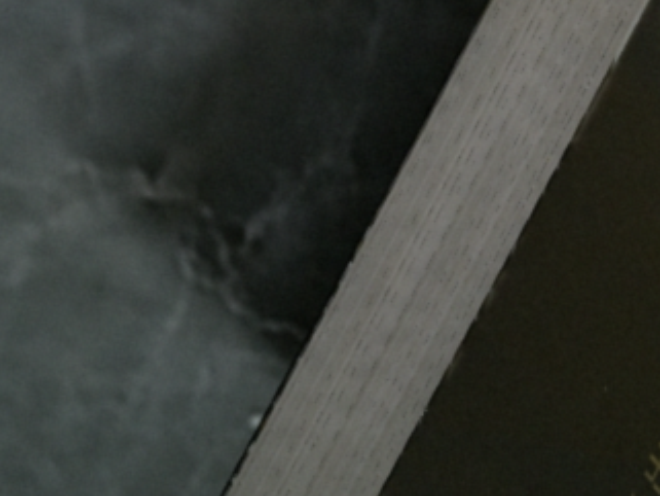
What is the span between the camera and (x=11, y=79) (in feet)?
0.577

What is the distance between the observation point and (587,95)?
0.157 m

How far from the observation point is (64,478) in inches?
7.64

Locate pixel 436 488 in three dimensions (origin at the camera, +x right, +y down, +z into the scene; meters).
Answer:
(0.007, 0.016, 0.150)

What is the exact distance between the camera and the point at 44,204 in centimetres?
18.2

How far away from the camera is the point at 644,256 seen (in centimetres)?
16.4

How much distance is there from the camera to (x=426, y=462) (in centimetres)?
14.9

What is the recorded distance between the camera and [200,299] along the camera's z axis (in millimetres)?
196

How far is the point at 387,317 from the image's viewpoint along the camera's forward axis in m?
0.155

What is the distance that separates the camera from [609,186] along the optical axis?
15.9 cm
